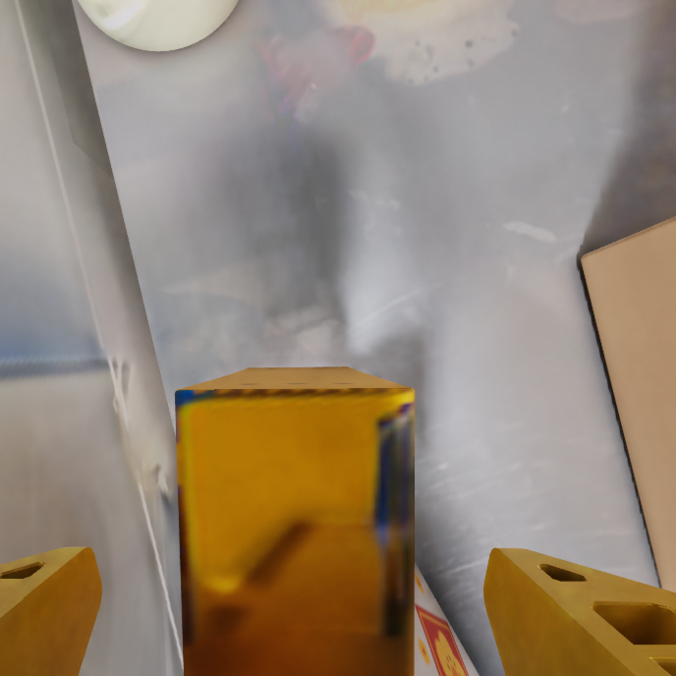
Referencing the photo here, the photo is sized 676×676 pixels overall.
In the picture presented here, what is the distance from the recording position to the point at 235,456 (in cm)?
11.1

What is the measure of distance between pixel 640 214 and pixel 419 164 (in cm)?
12.3

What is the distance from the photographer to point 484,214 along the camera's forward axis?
0.283 meters

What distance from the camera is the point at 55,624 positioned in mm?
72

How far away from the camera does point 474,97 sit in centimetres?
28.4

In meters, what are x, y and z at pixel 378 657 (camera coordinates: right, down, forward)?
(0.010, 0.078, 0.112)

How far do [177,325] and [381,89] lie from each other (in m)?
0.170

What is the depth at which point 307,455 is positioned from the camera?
4.43 inches

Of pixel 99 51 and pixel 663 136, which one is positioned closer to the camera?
pixel 99 51

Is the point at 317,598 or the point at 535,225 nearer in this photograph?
the point at 317,598

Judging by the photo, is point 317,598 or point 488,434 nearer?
point 317,598

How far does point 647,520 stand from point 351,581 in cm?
23.9

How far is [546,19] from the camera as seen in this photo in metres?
0.289

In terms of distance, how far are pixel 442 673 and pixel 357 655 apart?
128 millimetres

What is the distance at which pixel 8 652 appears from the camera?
0.060m

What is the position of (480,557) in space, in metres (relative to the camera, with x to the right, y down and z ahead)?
(0.081, 0.128, 0.276)

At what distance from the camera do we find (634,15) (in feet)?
0.960

